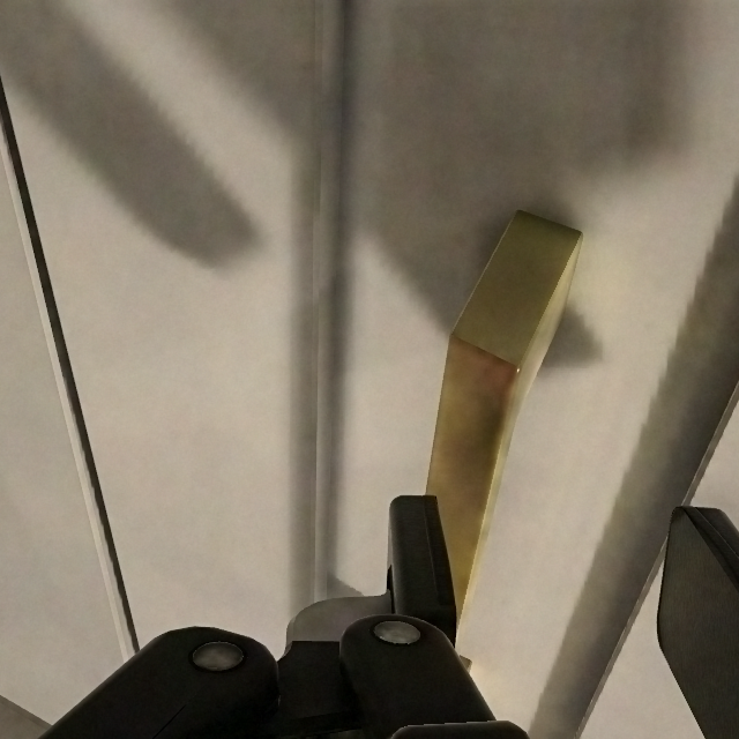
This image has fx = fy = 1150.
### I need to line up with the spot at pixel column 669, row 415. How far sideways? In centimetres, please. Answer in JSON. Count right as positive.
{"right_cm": 2.0}

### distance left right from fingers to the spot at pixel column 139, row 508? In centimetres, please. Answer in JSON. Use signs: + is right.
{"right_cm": -7.5}

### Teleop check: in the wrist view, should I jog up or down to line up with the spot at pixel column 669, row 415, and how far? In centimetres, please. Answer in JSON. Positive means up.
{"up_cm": 1.7}

